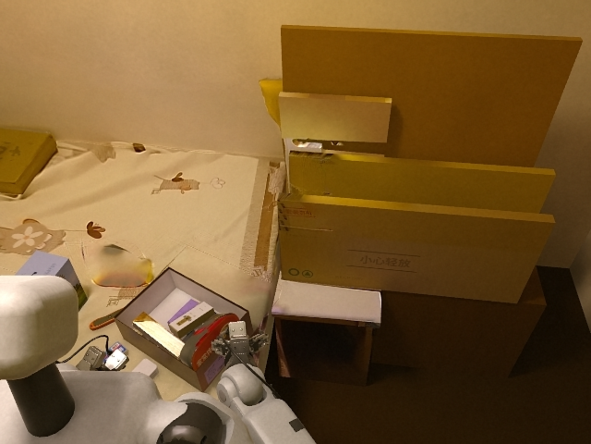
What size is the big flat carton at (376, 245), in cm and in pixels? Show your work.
Physical size ≈ 83.2 cm
Opposite edges: (278, 238), (538, 259)
Size in pixels = sqrt((538 - 278)^2 + (259 - 238)^2) = 261 px
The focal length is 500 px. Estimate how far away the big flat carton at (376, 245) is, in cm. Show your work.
Distance = focal length * physical size / size in pixels = 500 * 83.2 / 261 = 159.4 cm
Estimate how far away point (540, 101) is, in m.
1.545
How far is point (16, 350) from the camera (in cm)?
59.1
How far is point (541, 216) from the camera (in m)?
1.487
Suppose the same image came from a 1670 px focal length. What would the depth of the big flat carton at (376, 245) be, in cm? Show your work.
Distance = focal length * physical size / size in pixels = 1670 * 83.2 / 261 = 532.4 cm
